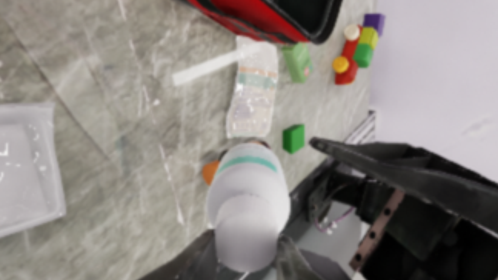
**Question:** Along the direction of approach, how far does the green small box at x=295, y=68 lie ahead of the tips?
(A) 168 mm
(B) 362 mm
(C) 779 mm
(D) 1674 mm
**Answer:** B

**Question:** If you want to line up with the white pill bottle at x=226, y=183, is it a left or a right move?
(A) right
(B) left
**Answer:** B

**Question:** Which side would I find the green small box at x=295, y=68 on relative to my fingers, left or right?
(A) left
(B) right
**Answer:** B

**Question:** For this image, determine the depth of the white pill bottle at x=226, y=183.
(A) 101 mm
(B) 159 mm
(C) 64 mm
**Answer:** B

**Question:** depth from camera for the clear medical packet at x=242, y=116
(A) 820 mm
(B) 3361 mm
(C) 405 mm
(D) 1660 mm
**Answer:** C

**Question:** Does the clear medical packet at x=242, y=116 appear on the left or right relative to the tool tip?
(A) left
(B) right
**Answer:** A

